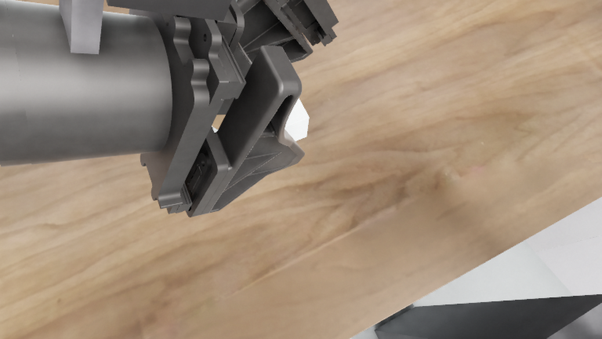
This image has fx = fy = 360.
deeper object, point (524, 12) vs point (236, 333) - point (524, 12)
camera range gap point (376, 30) over point (161, 334) - 14.0 cm
point (203, 4) depth from viewpoint - 7.9 cm
